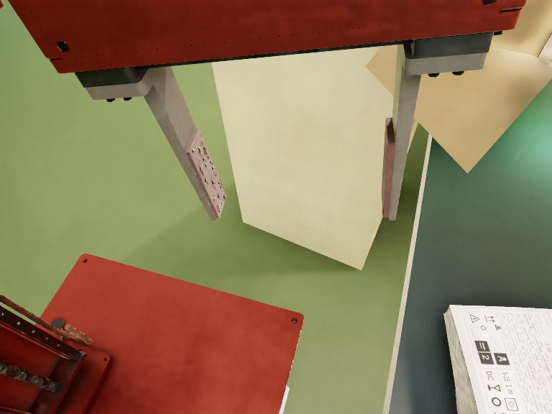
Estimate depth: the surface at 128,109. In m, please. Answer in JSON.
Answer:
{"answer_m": 1.63}
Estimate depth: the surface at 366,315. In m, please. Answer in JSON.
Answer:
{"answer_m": 1.08}
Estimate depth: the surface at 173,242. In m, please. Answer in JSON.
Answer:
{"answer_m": 1.24}
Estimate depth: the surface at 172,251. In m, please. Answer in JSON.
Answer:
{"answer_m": 1.22}
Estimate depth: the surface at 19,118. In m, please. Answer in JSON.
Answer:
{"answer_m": 1.62}
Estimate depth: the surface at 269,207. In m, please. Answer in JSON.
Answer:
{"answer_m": 1.12}
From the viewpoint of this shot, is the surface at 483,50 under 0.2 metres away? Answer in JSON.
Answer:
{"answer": true}
